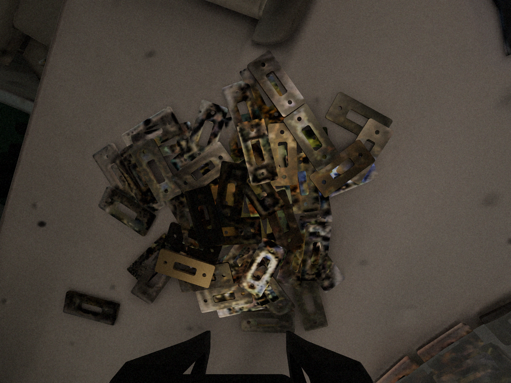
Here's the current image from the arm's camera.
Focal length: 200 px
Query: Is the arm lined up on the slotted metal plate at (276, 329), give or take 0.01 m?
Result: no
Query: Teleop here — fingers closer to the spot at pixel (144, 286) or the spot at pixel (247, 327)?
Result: the spot at pixel (247, 327)
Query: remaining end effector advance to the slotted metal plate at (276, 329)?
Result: 0.026 m
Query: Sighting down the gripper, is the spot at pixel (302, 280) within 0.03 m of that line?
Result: no
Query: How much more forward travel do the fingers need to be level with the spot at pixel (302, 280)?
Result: 0.010 m
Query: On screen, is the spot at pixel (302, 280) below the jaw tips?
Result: no
